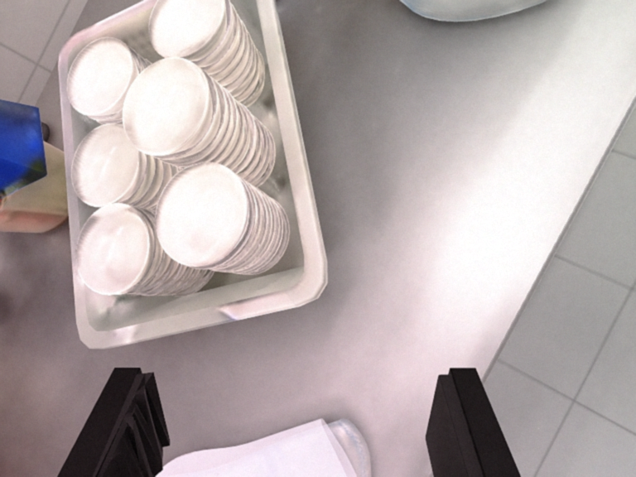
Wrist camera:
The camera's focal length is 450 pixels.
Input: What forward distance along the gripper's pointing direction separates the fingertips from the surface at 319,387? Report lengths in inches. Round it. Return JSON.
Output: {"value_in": 8}
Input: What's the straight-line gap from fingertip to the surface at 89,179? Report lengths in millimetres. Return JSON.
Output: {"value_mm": 359}
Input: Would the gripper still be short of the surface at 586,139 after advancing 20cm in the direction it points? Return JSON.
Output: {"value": true}
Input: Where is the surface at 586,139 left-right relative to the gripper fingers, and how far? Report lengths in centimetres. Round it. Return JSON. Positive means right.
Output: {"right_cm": 23}
